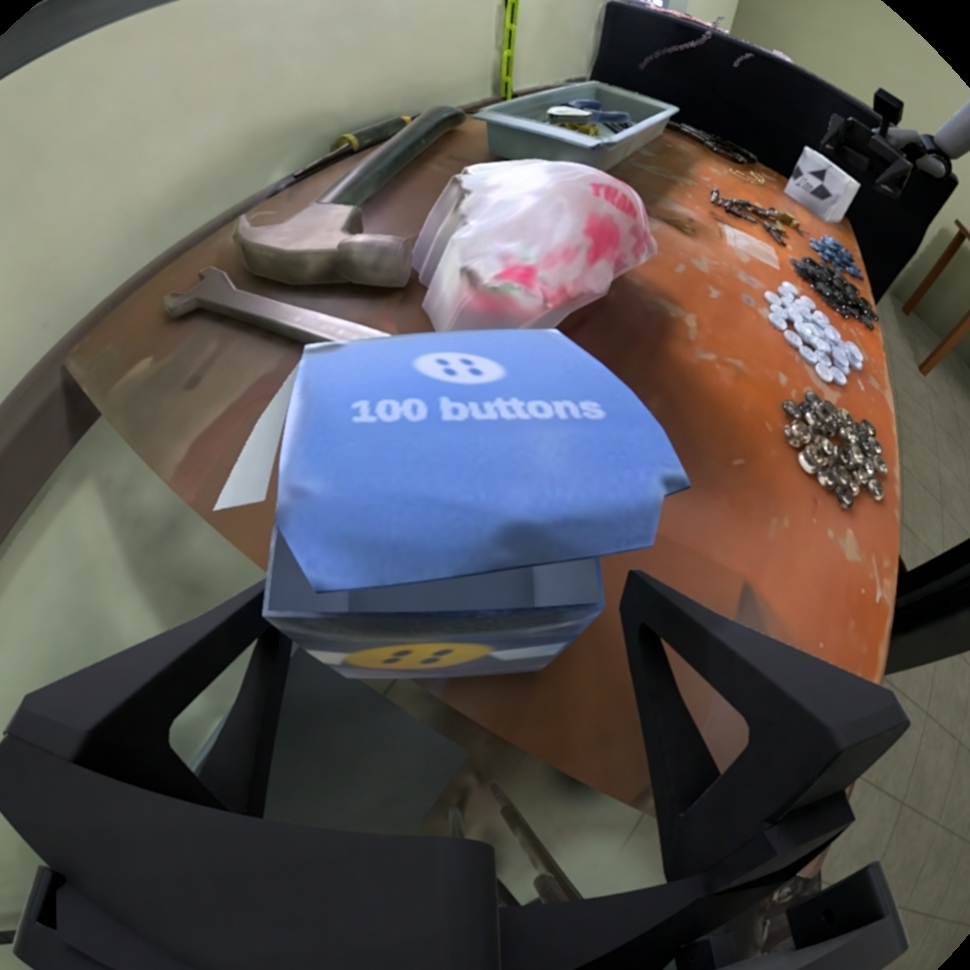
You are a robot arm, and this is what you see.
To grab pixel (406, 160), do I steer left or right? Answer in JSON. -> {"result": "left"}
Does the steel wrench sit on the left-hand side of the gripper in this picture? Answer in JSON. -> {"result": true}
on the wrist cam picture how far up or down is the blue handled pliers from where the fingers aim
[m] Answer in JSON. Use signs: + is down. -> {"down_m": -0.235}
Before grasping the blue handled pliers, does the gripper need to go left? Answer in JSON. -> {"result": false}
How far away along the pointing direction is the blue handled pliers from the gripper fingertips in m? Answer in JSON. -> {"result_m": 0.353}
